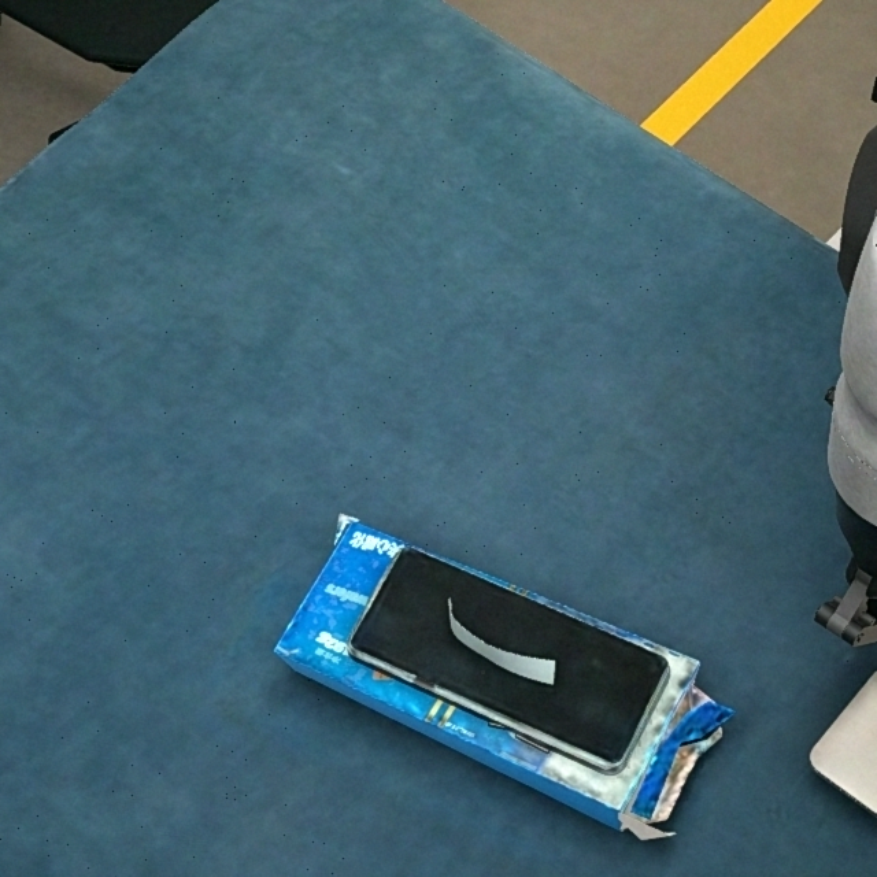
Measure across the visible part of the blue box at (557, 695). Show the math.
Real span ≈ 23.1 cm
Opposite edges: (318, 577), (694, 763)
Apparent span = √((694 - 318)² + (763 - 577)²) = 419 px
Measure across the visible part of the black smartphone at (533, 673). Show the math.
Real span ≈ 16.7 cm
Opposite edges: (368, 601), (647, 723)
Apparent span = √((647 - 368)² + (723 - 601)²) = 305 px
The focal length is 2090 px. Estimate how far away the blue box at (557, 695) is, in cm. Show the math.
Distance = focal length × real span / apparent span = 2090 × 23.1 / 419 = 115.2 cm
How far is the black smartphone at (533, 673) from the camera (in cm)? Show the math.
Distance = focal length × real span / apparent span = 2090 × 16.7 / 305 = 114.4 cm
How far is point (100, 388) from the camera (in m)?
1.291
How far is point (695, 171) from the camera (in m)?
1.366
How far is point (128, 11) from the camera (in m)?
1.820
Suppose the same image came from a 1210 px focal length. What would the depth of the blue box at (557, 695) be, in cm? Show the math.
Distance = focal length × real span / apparent span = 1210 × 23.1 / 419 = 66.7 cm
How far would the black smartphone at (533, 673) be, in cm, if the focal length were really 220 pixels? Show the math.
Distance = focal length × real span / apparent span = 220 × 16.7 / 305 = 12.0 cm
